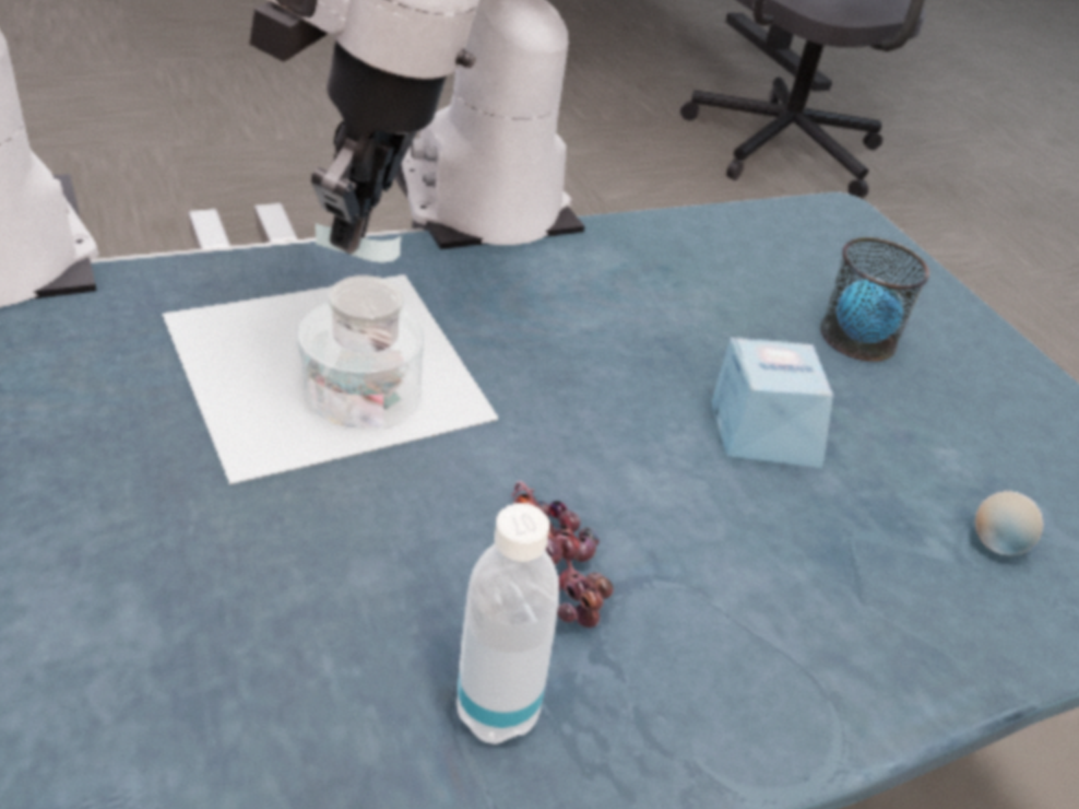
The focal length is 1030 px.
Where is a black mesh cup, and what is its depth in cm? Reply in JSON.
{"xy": [843, 343], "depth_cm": 108.3}
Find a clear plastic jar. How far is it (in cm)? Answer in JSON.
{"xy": [342, 410], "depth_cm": 84.9}
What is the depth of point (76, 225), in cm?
99.7
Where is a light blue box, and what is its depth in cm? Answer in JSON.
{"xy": [794, 419], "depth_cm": 89.5}
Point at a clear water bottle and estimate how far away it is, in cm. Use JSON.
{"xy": [493, 621], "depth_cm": 59.9}
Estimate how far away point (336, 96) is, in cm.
68.7
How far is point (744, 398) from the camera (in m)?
0.885
